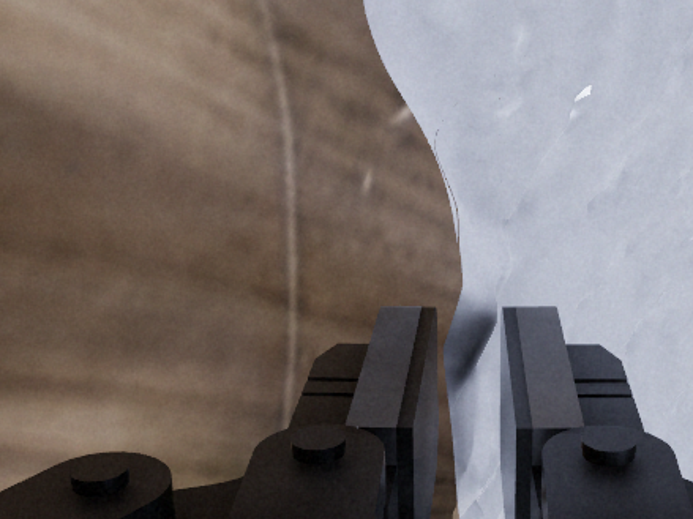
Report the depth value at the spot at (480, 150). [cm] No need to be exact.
It's about 16 cm away.

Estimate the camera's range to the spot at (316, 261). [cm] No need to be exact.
The spot at (316, 261) sits about 19 cm away.

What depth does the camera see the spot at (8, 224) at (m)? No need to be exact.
The depth is 0.15 m.

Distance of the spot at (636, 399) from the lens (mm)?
It's 251 mm away.

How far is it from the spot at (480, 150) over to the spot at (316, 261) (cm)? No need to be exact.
That's roughly 4 cm.

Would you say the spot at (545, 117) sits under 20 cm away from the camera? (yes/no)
yes

